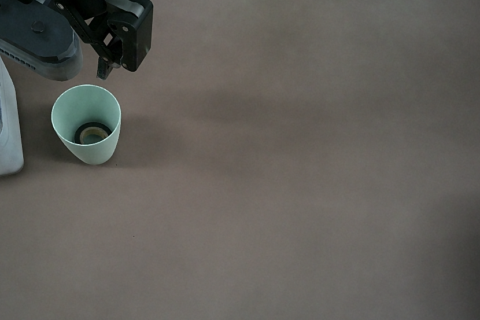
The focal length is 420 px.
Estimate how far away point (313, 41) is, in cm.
70.1
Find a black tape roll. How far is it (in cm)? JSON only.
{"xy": [84, 131], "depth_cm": 57.1}
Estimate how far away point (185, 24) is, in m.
0.690
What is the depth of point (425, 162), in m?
0.636
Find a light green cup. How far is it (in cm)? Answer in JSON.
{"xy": [103, 105], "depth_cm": 54.9}
